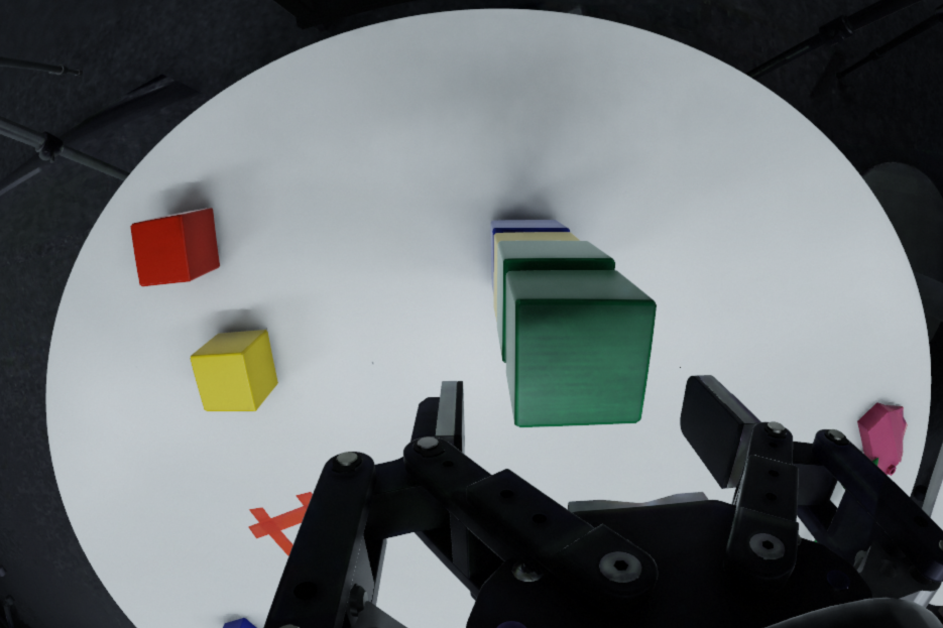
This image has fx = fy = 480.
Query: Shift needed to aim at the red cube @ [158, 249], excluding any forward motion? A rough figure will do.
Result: left: 26 centimetres / up: 4 centimetres
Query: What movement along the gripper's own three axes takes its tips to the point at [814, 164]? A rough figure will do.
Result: right: 25 centimetres / up: 11 centimetres / forward: 20 centimetres
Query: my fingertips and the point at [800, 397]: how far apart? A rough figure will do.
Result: 37 centimetres
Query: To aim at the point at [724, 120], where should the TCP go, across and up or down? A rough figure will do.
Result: right: 16 centimetres / up: 13 centimetres
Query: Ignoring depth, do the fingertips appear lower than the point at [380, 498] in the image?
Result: no
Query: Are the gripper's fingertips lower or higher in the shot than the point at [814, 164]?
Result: lower
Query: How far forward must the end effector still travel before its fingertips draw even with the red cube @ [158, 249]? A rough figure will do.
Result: 15 centimetres
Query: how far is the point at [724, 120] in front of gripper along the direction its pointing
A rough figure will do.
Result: 20 centimetres
